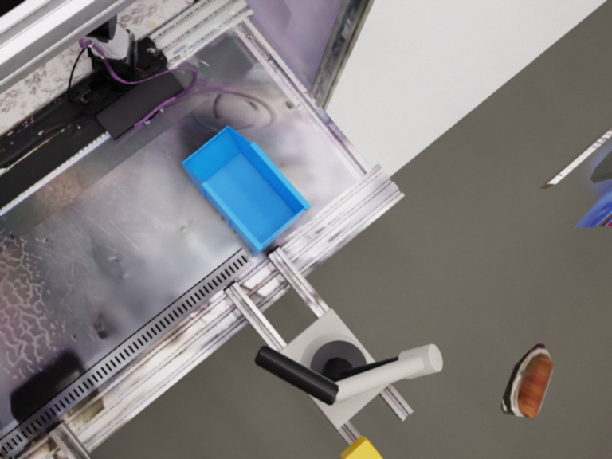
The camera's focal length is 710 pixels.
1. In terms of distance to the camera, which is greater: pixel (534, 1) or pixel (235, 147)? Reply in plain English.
I think pixel (534, 1).
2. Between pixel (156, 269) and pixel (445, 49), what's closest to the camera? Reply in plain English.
Pixel (156, 269) is closest.
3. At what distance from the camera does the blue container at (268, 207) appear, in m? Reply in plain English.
1.48 m from the camera.
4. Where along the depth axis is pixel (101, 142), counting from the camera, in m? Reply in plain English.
Looks like 1.47 m.
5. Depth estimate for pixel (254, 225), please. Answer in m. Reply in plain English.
About 1.47 m.
